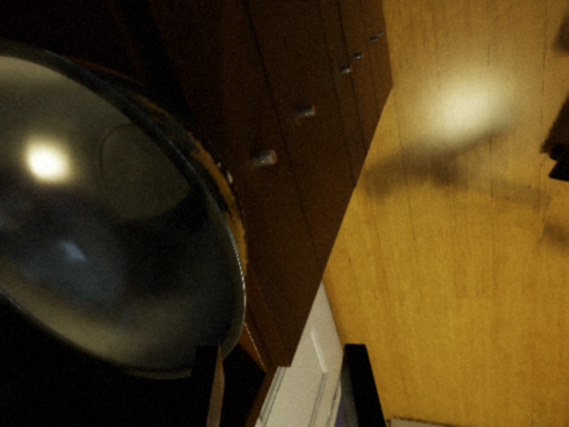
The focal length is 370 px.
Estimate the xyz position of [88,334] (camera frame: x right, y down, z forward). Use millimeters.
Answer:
(-133, 82, 253)

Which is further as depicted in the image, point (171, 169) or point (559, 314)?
point (559, 314)

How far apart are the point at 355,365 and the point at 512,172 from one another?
1.348 m

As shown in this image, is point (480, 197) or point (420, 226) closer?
point (480, 197)

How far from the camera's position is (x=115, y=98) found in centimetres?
13.3

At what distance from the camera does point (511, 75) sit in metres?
1.092

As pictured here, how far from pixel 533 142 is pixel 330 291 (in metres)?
0.992

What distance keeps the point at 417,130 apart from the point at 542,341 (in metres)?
1.050

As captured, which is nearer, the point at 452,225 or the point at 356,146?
the point at 356,146

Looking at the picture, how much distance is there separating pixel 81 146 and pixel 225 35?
0.126m

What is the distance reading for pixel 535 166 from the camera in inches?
47.22

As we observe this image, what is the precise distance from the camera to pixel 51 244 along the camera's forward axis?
26.4cm

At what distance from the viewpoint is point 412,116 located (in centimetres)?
123.7

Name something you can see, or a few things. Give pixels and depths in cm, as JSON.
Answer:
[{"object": "cabinet drawer", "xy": [290, 86], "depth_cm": 38.0}]

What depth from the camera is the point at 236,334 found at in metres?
0.182

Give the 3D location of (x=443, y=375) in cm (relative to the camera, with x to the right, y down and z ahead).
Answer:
(77.1, 78.2, 180.7)

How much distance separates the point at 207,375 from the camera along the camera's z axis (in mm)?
109

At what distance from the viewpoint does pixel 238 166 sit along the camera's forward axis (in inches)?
10.78
